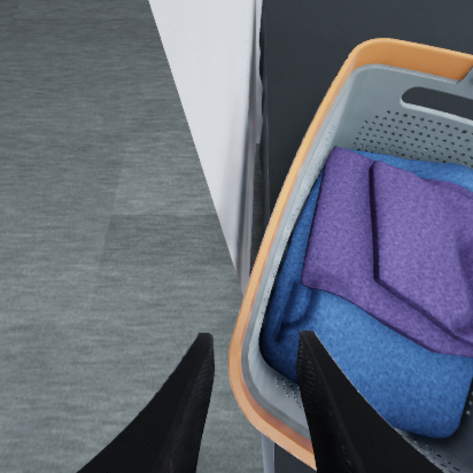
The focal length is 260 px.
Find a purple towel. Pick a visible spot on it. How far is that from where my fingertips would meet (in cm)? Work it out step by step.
Where the fingertips would meet: at (256, 349), depth ~ 11.3 cm
Purple towel: at (450, 249), depth ~ 28.7 cm
Forward = object depth - fingertip depth = 28.7 - 11.3 = 17.4 cm
Right of the fingertips ~ 21.8 cm
Down from the fingertips ~ -3.4 cm
Distance = sqrt(forward**2 + right**2 + down**2) = sqrt(17.4**2 + 21.8**2 + (-3.4)**2) = 28.1 cm
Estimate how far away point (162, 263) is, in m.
1.156
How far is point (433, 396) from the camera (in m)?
0.271
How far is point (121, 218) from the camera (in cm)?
123.7
